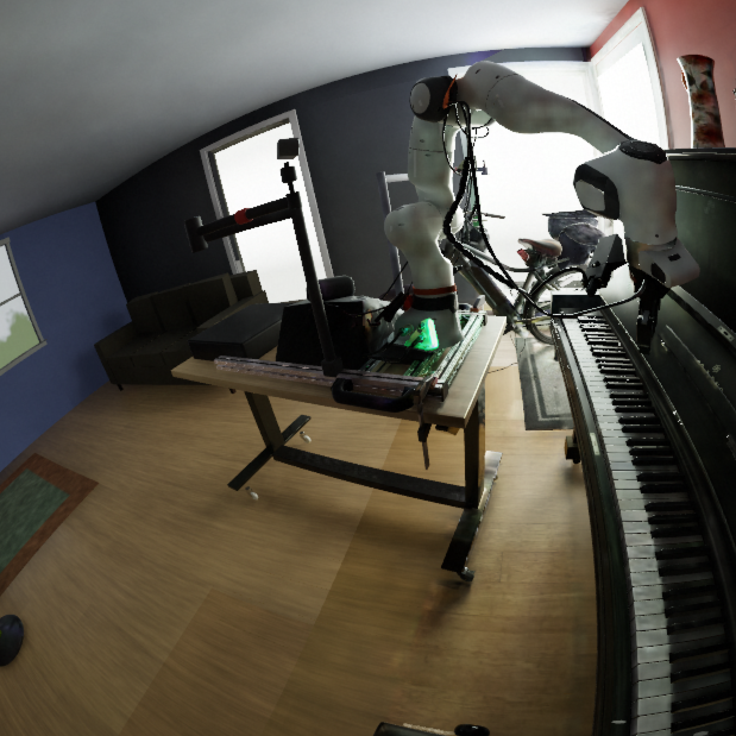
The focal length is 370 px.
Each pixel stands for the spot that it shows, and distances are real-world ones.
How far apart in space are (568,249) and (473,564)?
5.755 feet

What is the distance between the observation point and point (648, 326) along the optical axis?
0.448 m

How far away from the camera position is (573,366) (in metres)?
0.894

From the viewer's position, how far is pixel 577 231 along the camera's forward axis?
5.732 feet

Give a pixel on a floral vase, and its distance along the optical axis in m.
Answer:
(702, 127), 0.587 m

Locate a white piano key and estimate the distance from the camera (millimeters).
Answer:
(660, 620), 290 millimeters

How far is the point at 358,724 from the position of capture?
728mm

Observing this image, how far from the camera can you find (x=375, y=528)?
144.3 cm

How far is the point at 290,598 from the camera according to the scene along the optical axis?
1.192 m

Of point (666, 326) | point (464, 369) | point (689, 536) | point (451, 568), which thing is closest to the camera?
point (689, 536)

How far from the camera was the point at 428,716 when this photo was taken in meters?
0.722

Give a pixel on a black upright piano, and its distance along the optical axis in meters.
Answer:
(610,653), 0.304 meters

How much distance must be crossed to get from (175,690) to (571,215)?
3087mm

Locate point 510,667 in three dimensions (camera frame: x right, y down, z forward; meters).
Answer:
(0.435, 0.914, 0.802)

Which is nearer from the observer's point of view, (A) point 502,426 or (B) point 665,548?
(B) point 665,548

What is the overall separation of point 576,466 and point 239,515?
1620 millimetres

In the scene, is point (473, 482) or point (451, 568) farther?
point (473, 482)

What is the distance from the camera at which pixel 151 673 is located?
34.77 inches

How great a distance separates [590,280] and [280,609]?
55.46 inches

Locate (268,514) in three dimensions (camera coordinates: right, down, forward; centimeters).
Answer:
(-47.7, 69.6, 161.8)
